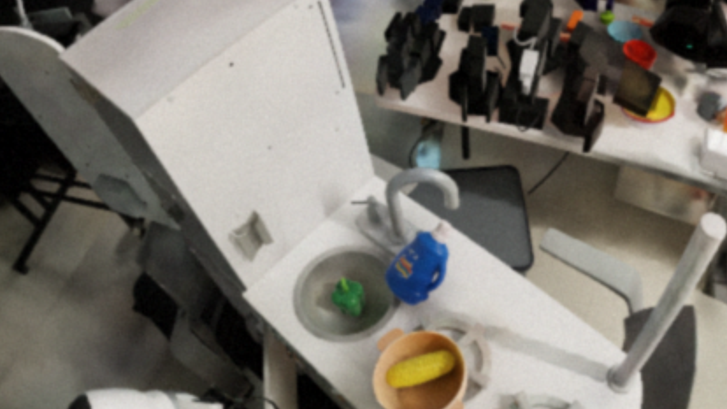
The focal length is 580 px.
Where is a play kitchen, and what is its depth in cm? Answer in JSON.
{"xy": [262, 85], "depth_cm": 68.9}
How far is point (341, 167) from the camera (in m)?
0.89
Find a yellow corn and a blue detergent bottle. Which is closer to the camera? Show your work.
Yellow corn: at (425, 367), depth: about 69.9 cm
Blue detergent bottle: at (410, 288), depth: about 77.9 cm
Comparison: 69.9 < 77.9
Closer: yellow corn
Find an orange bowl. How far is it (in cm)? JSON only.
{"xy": [392, 344], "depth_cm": 72.3}
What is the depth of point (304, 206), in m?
0.88
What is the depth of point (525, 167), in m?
1.92
